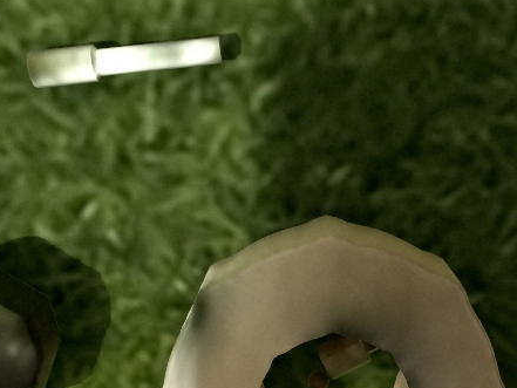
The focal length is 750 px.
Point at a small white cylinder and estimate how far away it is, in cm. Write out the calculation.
Pixel: (120, 61)
Edges: (28, 70), (221, 49)
Span in pixels = √((221 - 28)² + (70 - 49)²) = 194 px
Actual span ≈ 3.1 cm
Distance from the camera = focal length × actual span / span in pixels = 750 × 3.1 / 194 = 12.0 cm
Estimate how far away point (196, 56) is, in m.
0.124
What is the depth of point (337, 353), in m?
0.136
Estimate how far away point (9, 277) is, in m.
0.132
